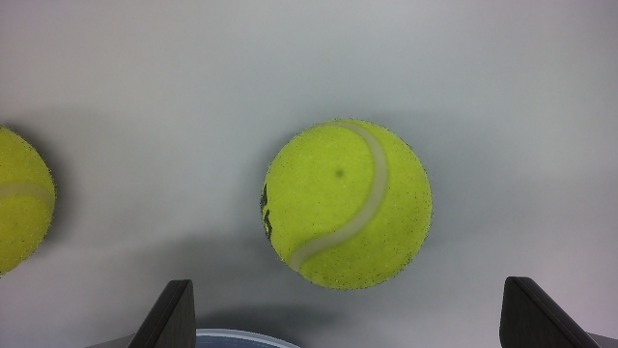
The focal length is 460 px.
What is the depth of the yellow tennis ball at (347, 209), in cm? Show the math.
Physical size ≈ 6.1 cm
Endpoints: (320, 122), (372, 285)
Size in the image = √((372 - 320)² + (285 - 122)²) = 171 px
Depth = focal length · physical size / size in the image = 460 · 6.1 / 171 = 16.4 cm
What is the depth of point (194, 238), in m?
0.224
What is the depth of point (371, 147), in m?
0.161
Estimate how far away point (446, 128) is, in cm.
21.1
